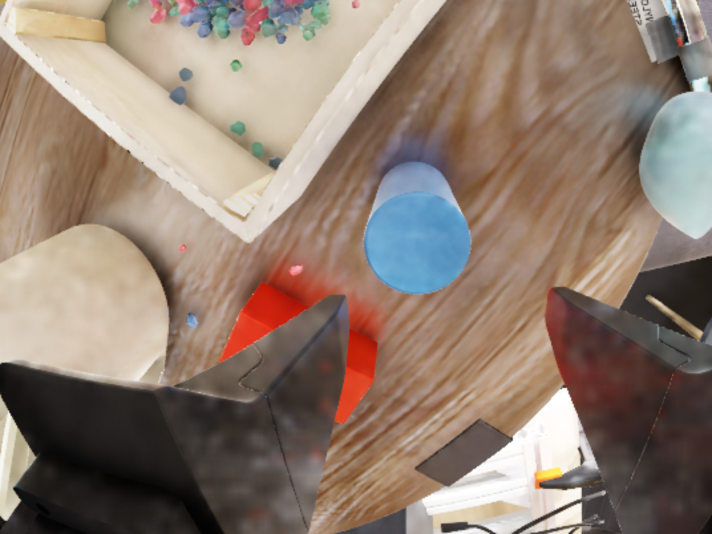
Camera-to-point at (283,294) range, in mm?

Roughly 193 mm

Can you tell if the point at (660,251) is closer to the camera than the teal spoon located at (696,133)?

No

Between the blue block located at (407,231) and the point at (76,169), which is further from where the shot was taken?

The point at (76,169)

Need the farther of the point at (242,40) and the point at (545,250) from the camera.

The point at (545,250)

What depth would a depth sensor at the camera report for the point at (441,299), in mm?

Roughly 187 mm

